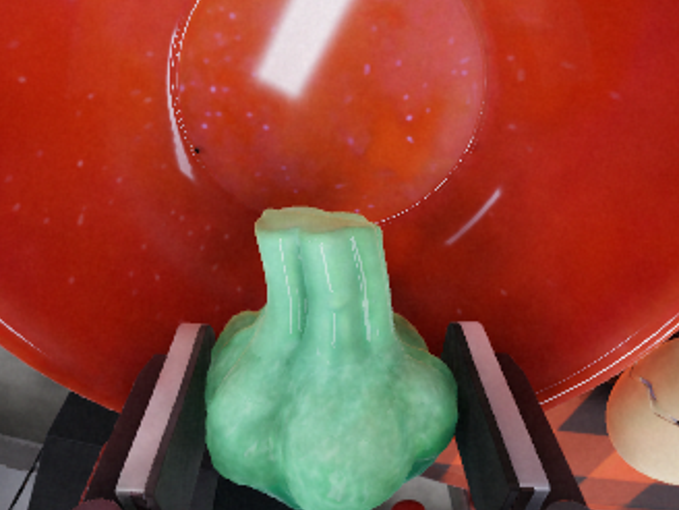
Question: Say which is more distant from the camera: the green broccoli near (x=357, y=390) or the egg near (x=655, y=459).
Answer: The egg is further away.

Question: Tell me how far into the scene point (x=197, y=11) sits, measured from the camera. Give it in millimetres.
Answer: Maybe 97 millimetres.

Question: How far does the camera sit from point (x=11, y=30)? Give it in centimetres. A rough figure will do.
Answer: I'd say 7 centimetres.

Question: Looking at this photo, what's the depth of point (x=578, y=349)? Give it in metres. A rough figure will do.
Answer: Maybe 0.11 metres.

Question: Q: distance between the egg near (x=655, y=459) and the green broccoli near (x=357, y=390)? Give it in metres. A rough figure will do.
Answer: Roughly 0.16 metres in a straight line.

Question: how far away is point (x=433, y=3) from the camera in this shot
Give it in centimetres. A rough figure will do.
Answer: Maybe 10 centimetres.

